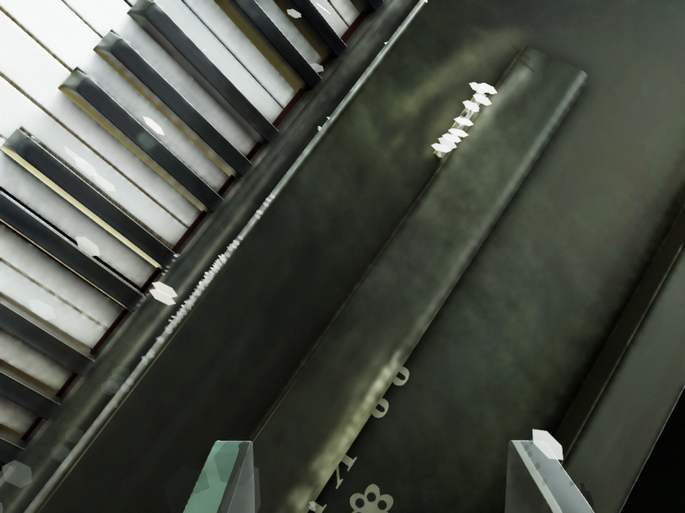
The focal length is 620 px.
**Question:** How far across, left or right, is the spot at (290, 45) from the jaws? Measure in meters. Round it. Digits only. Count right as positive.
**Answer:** -0.04

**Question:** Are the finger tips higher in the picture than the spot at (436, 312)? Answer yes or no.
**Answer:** No

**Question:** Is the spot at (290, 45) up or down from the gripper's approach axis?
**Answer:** up

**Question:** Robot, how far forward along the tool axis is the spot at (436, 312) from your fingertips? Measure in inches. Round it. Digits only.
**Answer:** 6

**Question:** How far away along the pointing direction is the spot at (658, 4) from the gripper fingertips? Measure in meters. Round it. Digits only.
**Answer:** 0.22

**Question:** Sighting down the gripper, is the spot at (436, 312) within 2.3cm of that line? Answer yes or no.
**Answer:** No

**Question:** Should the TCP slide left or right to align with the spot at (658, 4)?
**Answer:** right

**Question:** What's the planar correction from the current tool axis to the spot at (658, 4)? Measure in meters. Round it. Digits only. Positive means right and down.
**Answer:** [0.16, -0.14]

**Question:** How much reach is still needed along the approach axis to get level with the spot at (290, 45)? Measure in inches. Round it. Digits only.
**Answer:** 10

